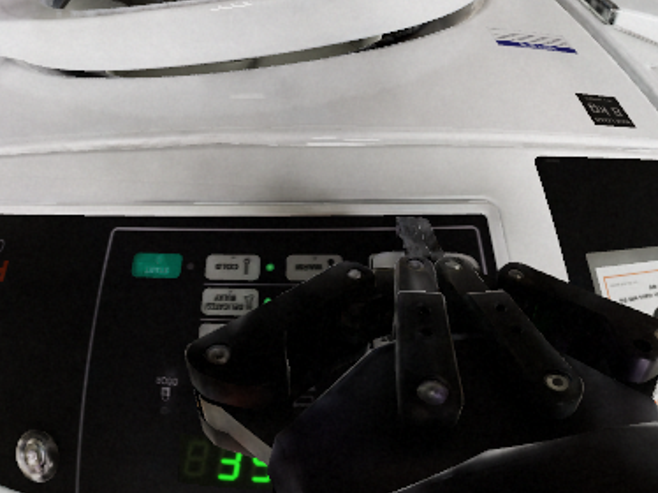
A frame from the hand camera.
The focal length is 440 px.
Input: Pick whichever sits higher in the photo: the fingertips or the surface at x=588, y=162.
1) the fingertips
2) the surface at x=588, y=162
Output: 2
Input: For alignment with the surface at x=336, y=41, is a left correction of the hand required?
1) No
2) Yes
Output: 2
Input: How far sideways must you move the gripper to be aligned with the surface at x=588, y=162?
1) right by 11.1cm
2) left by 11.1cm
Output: 1
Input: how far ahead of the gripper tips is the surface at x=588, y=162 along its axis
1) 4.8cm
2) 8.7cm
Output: 1
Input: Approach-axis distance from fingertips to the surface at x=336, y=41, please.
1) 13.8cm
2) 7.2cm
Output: 1
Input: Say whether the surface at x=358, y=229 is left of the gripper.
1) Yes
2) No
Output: 1
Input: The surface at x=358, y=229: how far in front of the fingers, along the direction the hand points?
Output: 1.7cm.
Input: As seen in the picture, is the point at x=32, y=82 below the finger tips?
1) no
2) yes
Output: 1
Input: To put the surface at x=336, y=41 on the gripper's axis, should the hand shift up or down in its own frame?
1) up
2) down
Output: 1
